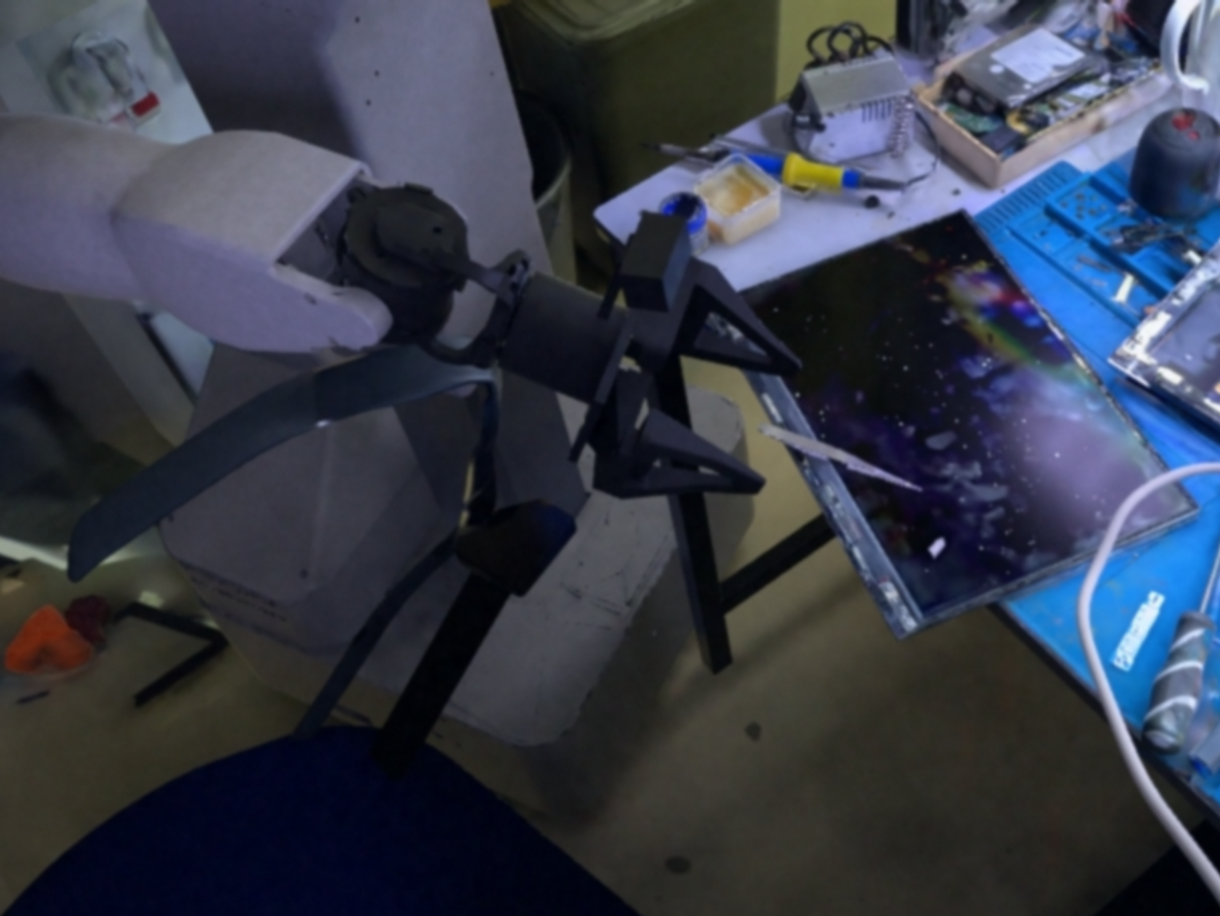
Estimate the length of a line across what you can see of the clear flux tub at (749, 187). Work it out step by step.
Physical size ≈ 6.2 cm
Edges: (719, 164), (756, 230)
Size in pixels = √((756 - 719)² + (230 - 164)²) = 76 px
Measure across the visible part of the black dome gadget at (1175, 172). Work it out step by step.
Physical size ≈ 8.2 cm
Edges: (1164, 220), (1192, 108)
Size in pixels = √((1192 - 1164)² + (220 - 108)²) = 115 px
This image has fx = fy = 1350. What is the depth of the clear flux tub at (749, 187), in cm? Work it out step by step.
Depth = focal length · physical size / size in pixels = 1350 · 6.2 / 76 = 110.1 cm
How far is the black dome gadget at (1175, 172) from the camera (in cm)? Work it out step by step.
Depth = focal length · physical size / size in pixels = 1350 · 8.2 / 115 = 96.3 cm
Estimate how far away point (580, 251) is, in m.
2.147
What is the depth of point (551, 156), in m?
1.951
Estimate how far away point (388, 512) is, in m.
1.473
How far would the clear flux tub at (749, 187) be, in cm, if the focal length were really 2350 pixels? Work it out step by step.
Depth = focal length · physical size / size in pixels = 2350 · 6.2 / 76 = 191.7 cm
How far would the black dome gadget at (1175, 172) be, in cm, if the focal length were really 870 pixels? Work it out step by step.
Depth = focal length · physical size / size in pixels = 870 · 8.2 / 115 = 62.0 cm
